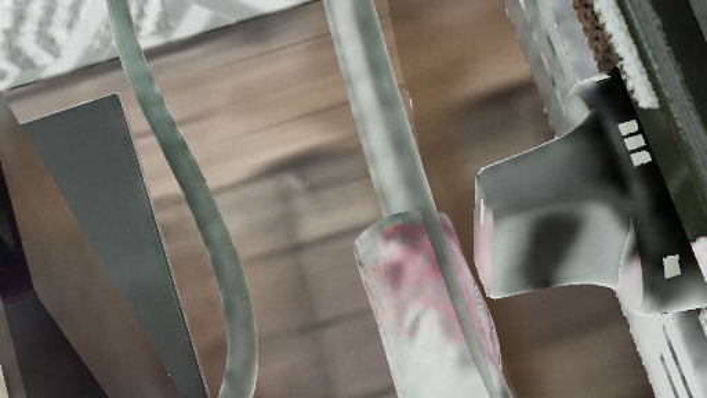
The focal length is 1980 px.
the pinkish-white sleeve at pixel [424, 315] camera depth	46 centimetres.
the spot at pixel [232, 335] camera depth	47 centimetres.
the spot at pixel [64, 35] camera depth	140 centimetres.
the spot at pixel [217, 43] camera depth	139 centimetres.
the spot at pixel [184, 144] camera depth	56 centimetres.
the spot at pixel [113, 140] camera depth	125 centimetres.
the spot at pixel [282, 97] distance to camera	137 centimetres.
